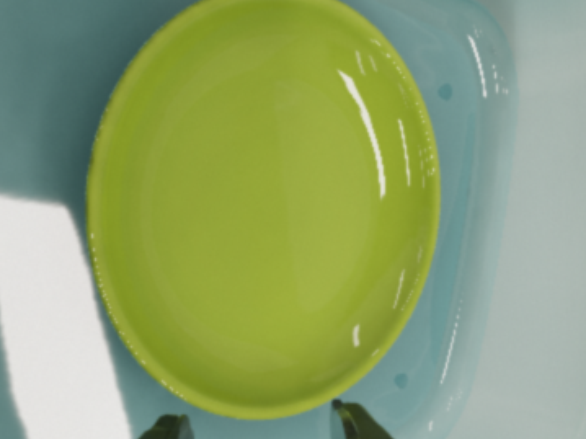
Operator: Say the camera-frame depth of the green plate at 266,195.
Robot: 27.7 centimetres.
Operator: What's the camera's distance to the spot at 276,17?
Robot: 26.6 centimetres.
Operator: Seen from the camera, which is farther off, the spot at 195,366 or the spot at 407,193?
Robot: The spot at 407,193.
